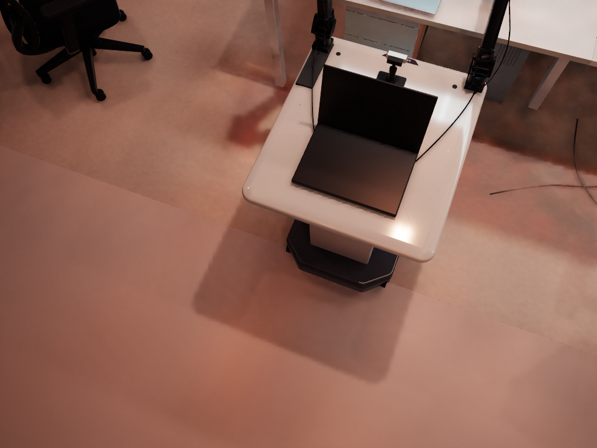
Query: In the actual world, the chair at 73,22 is how far from the open laptop at 354,161?
Result: Approx. 1.66 m.
Query: please estimate depth for point 582,160
Result: Approx. 2.52 m.
Query: i need the depth for point 283,174
Result: Approx. 1.72 m.
